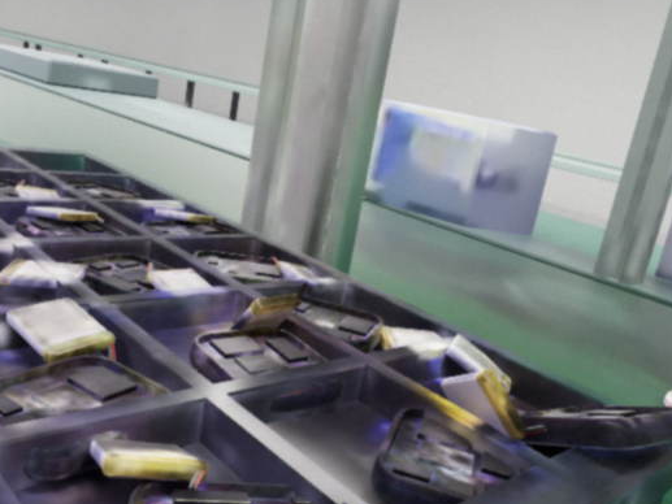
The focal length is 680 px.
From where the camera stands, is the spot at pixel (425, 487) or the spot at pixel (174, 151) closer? the spot at pixel (425, 487)
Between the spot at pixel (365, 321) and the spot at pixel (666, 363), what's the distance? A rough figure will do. approx. 28 cm
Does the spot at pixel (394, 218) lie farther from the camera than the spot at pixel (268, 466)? yes
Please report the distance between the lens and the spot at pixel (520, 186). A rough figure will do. approx. 80 cm
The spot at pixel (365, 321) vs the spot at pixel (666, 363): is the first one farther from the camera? no
